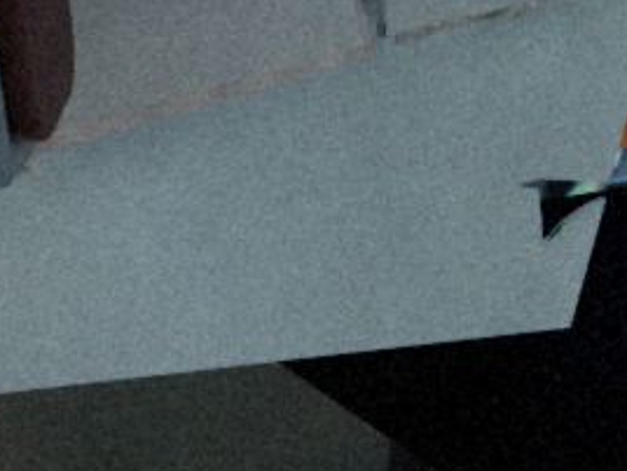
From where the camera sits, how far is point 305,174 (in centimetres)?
30.4

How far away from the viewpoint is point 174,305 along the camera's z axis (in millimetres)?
290

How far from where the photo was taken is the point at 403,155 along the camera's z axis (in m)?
0.33

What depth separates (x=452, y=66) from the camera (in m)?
0.33

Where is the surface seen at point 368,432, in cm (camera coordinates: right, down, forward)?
(8.6, 30.3, 172.8)

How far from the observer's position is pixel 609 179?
15.76 inches

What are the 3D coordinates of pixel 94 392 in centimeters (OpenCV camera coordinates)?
(-26.5, 19.0, 138.0)

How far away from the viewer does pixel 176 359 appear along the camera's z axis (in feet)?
0.97

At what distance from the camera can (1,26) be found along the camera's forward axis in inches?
4.66

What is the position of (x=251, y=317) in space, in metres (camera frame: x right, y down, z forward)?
(-0.017, 0.022, 0.309)

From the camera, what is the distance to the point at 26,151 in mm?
129

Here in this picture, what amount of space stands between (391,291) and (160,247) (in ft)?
0.29

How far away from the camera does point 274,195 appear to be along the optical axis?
0.30 meters
